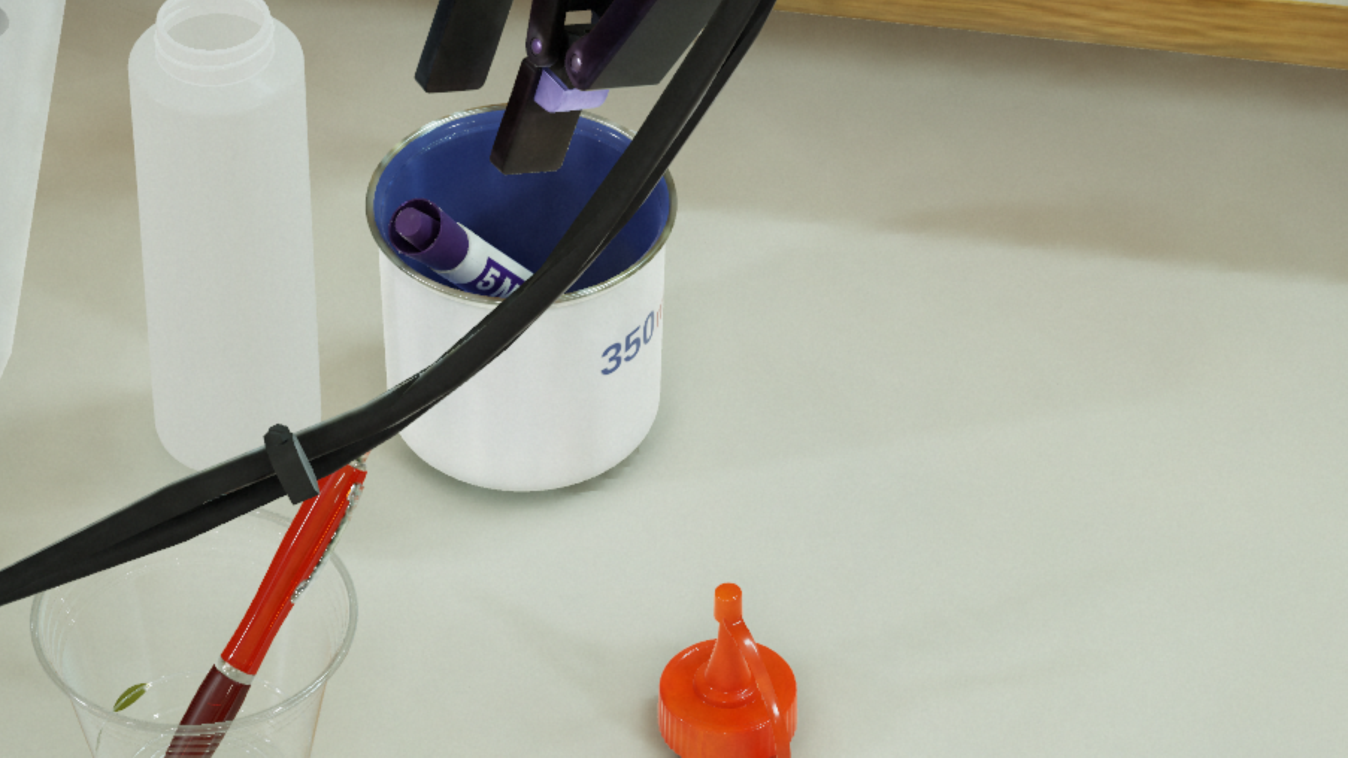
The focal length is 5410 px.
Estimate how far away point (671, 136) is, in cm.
99.6
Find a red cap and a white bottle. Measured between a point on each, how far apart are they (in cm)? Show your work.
Red cap: pixel (733, 719), depth ≈ 161.5 cm
White bottle: pixel (253, 343), depth ≈ 167.8 cm
Difference in the image plane ≈ 18.5 cm
Depth difference = 167.8 − 161.5 = 6.3 cm
Straight-line distance = √(difference in the image plane² + depth difference²) = √(18.5² + 6.3²) = 19.5 cm
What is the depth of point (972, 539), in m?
1.70
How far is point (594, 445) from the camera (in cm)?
170.1
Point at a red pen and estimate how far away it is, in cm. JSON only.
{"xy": [315, 522], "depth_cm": 157.3}
